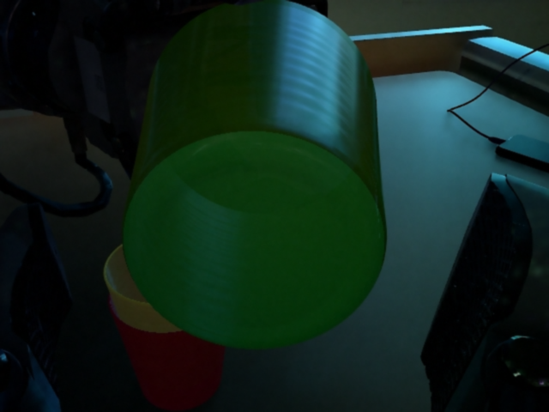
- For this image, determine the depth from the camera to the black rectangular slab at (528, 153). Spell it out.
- six hundred eighty-two millimetres
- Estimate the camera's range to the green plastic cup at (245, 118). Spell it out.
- one hundred two millimetres
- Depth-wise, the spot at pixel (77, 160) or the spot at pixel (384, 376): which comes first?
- the spot at pixel (77, 160)
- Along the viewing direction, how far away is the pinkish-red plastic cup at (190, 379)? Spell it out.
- three hundred thirty-six millimetres
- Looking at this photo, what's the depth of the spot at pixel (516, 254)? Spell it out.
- eighty-two millimetres
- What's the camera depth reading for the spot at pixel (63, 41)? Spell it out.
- two hundred twenty-two millimetres
